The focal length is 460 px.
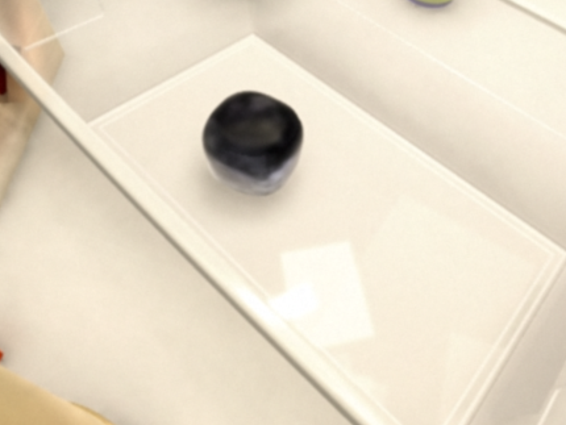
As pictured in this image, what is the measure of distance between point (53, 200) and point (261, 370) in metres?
0.158

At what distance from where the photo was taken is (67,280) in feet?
0.883

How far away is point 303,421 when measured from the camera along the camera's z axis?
0.231m

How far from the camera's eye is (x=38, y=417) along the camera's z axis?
11.7cm

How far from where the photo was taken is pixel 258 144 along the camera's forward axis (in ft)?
0.829

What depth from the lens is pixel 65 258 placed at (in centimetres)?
27.6

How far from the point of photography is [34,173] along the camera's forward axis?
0.305m

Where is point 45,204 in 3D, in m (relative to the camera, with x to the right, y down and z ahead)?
(-0.135, -0.008, 0.294)

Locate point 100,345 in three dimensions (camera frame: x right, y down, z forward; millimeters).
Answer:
(-86, 61, 252)

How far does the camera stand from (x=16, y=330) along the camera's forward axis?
257 mm

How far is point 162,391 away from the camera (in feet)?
0.788

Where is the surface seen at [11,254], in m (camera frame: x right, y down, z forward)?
(-0.143, 0.019, 0.278)

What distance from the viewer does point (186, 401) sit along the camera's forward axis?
23.7 cm
